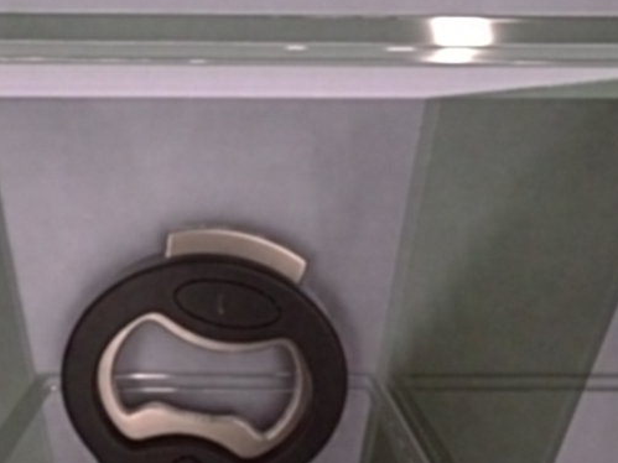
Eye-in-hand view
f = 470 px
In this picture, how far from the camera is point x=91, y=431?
66 mm
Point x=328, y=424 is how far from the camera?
73 mm
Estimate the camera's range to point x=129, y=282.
61 mm
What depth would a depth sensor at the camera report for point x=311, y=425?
72 mm
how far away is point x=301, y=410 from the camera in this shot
75 mm
